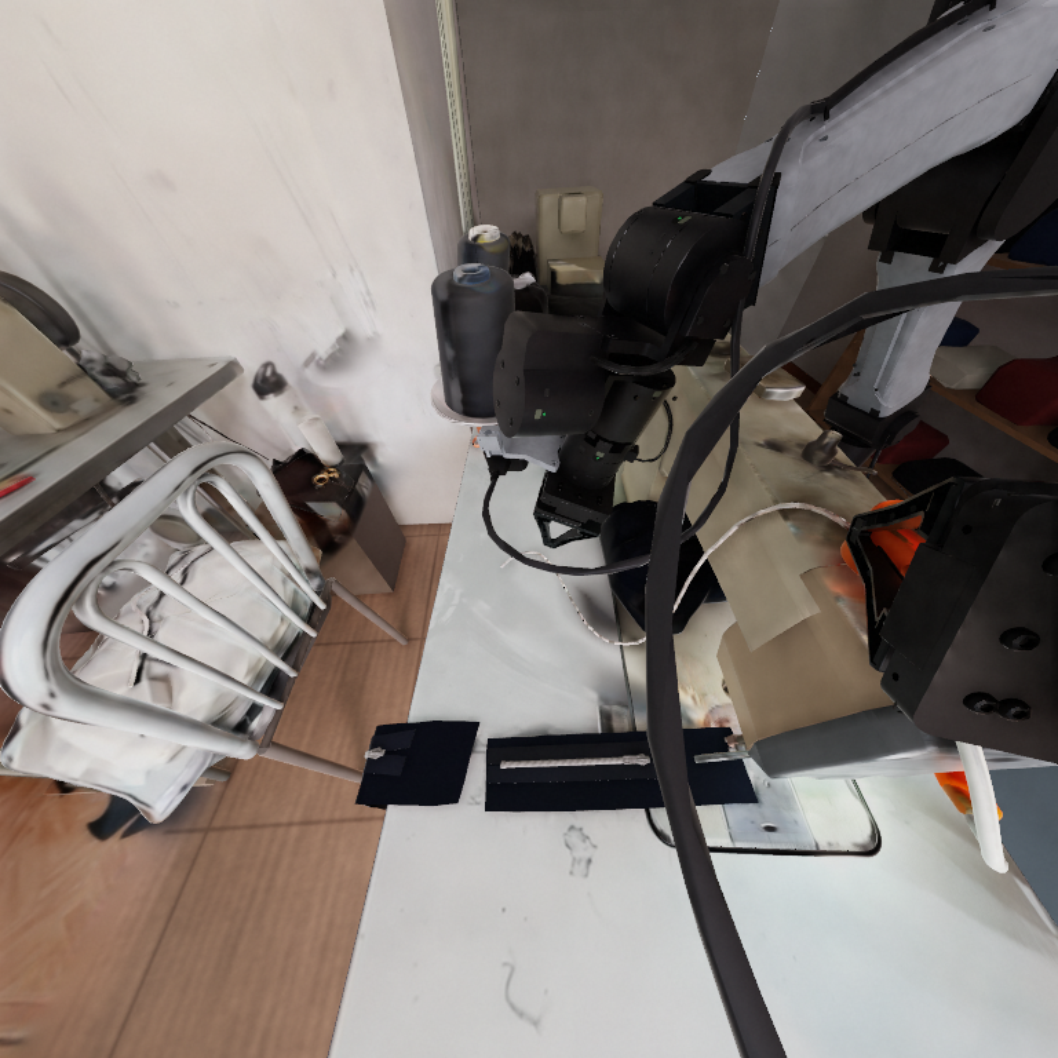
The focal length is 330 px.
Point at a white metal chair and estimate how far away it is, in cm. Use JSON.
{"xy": [44, 615], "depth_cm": 30.8}
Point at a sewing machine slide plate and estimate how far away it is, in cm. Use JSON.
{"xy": [770, 805], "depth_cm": 28.1}
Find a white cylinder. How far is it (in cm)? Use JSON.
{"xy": [307, 427], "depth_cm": 98.0}
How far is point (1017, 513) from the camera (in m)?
0.071
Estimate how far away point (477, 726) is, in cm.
32.7
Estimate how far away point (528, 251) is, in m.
1.224
